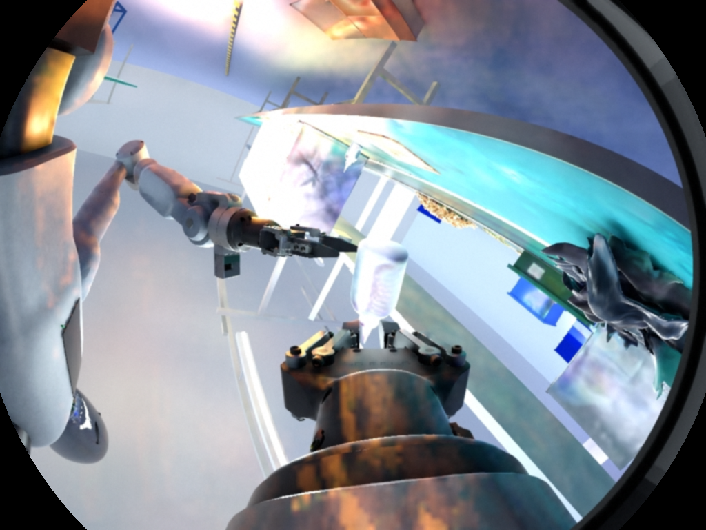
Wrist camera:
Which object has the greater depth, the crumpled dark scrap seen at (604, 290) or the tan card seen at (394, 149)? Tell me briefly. Farther: the tan card
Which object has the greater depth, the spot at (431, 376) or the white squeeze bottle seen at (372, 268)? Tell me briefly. Farther: the white squeeze bottle seen at (372, 268)
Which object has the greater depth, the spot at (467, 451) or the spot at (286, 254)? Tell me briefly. Farther: the spot at (286, 254)
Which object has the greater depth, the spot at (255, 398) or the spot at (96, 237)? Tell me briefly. Farther: the spot at (255, 398)
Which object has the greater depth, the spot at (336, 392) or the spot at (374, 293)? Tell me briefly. Farther: the spot at (374, 293)
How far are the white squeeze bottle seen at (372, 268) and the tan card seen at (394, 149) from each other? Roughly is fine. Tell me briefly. Somewhere around 42 centimeters.
